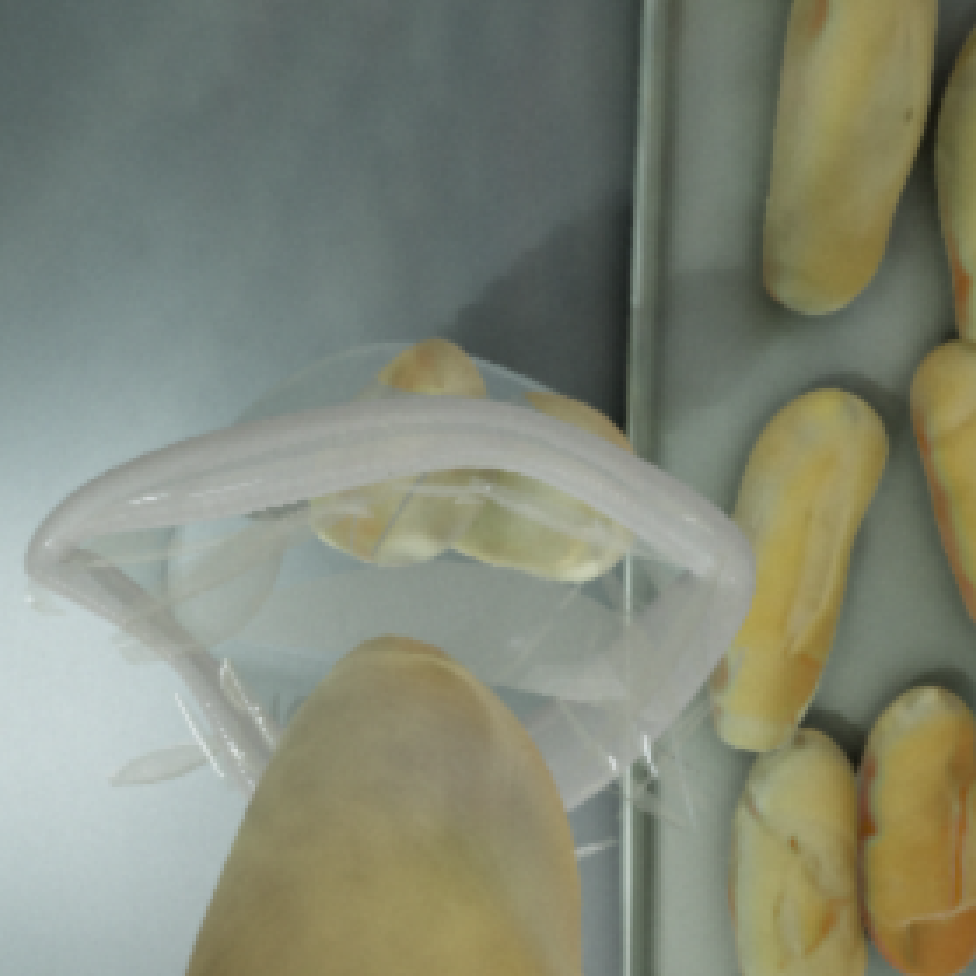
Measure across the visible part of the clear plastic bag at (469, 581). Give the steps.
Real size ≈ 17.2 cm
Edge pixels: (24, 553), (751, 600)
Apparent size = √((751 - 24)² + (600 - 553)²) = 729 px
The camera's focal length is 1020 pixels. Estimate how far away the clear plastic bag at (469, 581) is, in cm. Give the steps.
Distance = focal length × real size / apparent size = 1020 × 17.2 / 729 = 24.1 cm
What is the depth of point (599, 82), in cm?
41.2
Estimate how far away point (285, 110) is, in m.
0.412
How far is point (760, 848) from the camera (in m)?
0.440
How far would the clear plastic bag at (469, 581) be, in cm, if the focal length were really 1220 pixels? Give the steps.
Distance = focal length × real size / apparent size = 1220 × 17.2 / 729 = 28.8 cm
